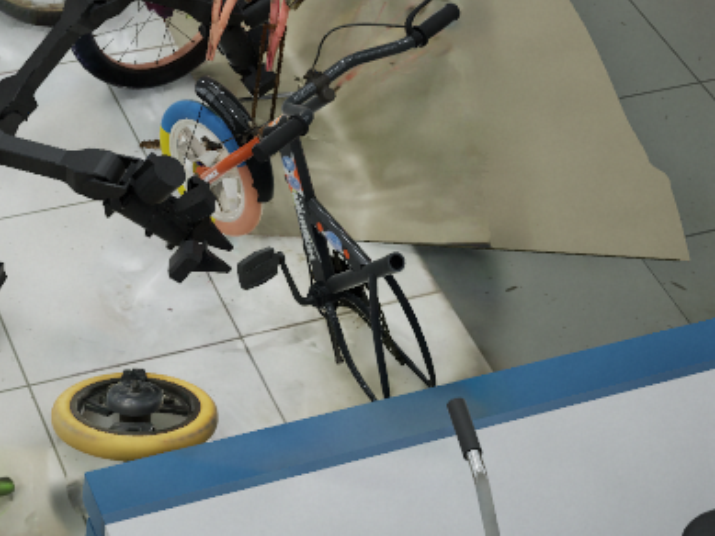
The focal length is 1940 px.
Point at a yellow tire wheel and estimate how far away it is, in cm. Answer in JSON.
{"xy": [142, 388], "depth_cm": 315.5}
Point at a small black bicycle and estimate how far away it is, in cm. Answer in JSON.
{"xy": [258, 149], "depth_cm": 294.7}
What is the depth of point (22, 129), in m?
3.75
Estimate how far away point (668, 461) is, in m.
3.12
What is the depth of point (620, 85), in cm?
404.5
